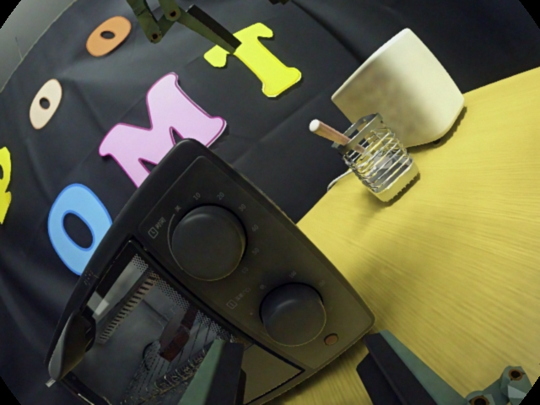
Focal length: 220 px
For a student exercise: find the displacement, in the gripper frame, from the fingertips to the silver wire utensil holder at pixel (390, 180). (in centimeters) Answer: right by 16.8 cm; up by 9.6 cm; forward by 22.4 cm
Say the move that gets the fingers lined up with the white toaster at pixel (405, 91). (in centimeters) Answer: right by 17.2 cm; up by 21.7 cm
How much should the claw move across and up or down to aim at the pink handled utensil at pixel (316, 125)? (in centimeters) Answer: right by 3.5 cm; up by 14.6 cm
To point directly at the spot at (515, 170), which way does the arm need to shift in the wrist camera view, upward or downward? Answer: up
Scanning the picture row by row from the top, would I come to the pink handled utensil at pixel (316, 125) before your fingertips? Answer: yes
